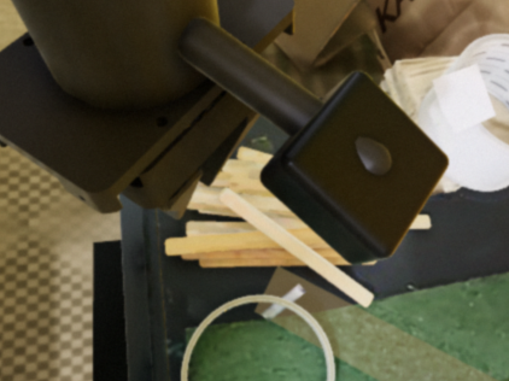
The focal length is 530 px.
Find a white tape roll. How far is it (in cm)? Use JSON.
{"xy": [455, 109], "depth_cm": 33.3}
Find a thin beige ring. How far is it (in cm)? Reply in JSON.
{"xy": [218, 311], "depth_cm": 33.6}
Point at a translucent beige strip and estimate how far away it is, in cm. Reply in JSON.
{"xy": [425, 370], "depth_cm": 36.3}
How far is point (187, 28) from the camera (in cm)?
15.0
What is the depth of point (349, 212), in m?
0.142
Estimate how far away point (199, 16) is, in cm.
15.4
